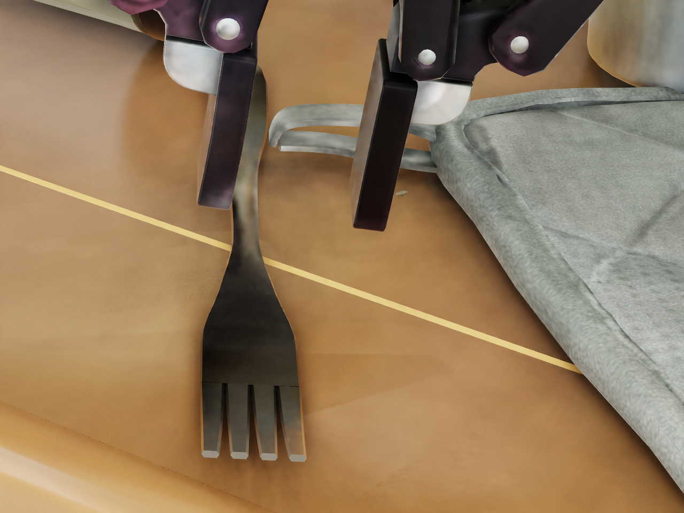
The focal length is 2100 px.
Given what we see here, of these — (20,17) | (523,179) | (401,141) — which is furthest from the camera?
(20,17)

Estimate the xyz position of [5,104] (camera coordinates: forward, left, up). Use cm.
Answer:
(52.0, 8.4, 3.8)

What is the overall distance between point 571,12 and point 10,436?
0.140 meters

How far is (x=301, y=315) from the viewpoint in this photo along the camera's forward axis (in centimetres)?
44.7

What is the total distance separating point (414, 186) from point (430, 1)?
8.9 cm

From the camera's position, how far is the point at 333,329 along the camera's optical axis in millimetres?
443

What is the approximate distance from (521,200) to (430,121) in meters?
0.044

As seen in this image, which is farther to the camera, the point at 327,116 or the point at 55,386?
the point at 327,116

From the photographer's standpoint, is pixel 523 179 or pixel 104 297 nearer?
pixel 104 297

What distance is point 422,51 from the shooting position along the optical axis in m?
0.428

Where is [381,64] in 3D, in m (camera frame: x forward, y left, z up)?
(0.442, -0.008, 0.040)

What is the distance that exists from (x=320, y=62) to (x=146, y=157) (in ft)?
0.249

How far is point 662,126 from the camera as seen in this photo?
522 millimetres

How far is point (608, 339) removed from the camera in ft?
1.408

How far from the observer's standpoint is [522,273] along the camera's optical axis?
1.495 feet

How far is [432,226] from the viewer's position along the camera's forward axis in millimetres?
488

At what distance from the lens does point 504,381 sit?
0.433 meters

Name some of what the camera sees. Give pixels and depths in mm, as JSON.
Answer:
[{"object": "utensil", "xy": [253, 318], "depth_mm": 434}]
